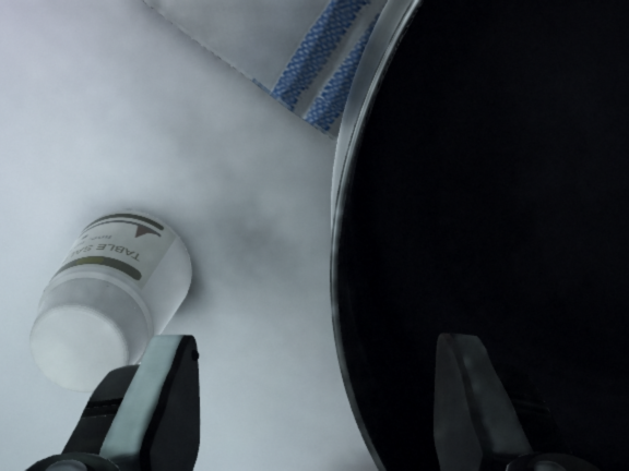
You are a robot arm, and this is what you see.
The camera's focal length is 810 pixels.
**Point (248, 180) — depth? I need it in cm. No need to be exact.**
29 centimetres

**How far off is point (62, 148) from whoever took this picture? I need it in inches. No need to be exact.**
11 inches

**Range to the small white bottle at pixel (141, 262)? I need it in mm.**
266 millimetres

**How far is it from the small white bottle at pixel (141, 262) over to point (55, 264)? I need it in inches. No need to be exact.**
2 inches

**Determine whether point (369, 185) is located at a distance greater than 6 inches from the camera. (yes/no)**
yes

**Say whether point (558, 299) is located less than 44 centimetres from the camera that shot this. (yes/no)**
yes

